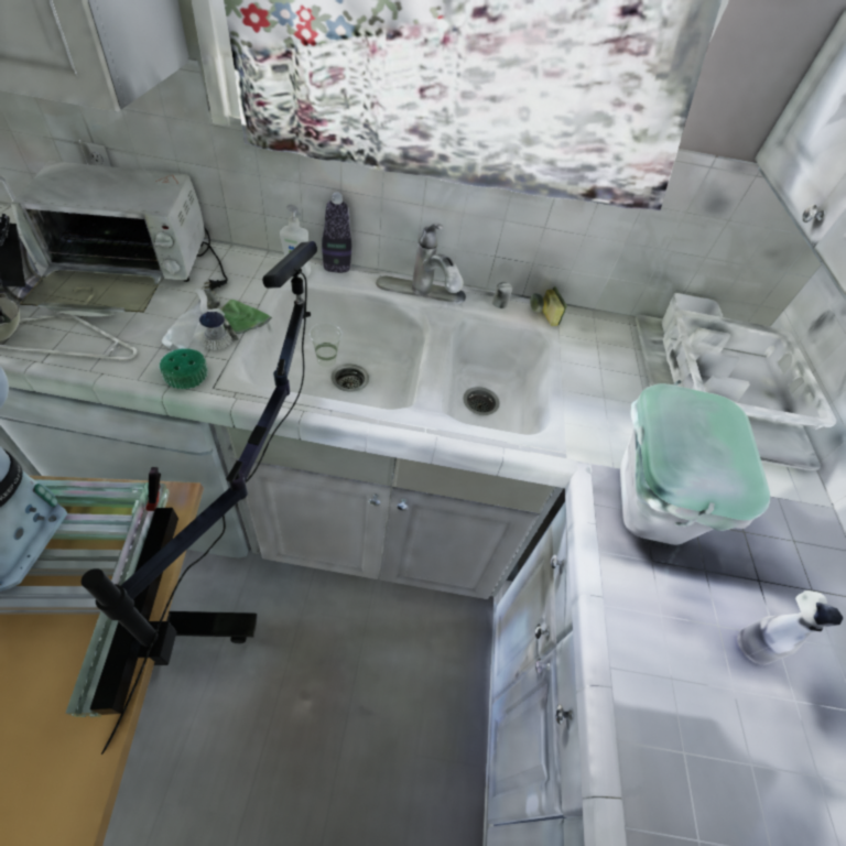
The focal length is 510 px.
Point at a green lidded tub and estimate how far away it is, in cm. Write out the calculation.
Location: (693, 464)
Edges: (666, 384), (703, 534)
Apparent size = √((703 − 666)² + (534 − 384)²) = 154 px
True size ≈ 30.0 cm
Depth = focal length × true size ÷ apparent size = 510 × 30.0 ÷ 154 = 99.4 cm
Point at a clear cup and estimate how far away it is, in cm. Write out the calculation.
Location: (331, 335)
Edges: (326, 323), (326, 366)
Apparent size = 366 − 323 = 43 px
True size ≈ 12.9 cm
Depth = focal length × true size ÷ apparent size = 510 × 12.9 ÷ 43 = 153.0 cm
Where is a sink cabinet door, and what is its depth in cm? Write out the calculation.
Location: (454, 533)
Edges: (385, 533), (513, 556)
Apparent size = √((513 − 385)² + (556 − 533)²) = 130 px
True size ≈ 38.7 cm
Depth = focal length × true size ÷ apparent size = 510 × 38.7 ÷ 130 = 151.8 cm
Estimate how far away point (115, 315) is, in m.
1.301
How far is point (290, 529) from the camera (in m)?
1.592
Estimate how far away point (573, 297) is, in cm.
155.0
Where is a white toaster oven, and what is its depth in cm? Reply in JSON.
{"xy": [100, 238], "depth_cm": 142.1}
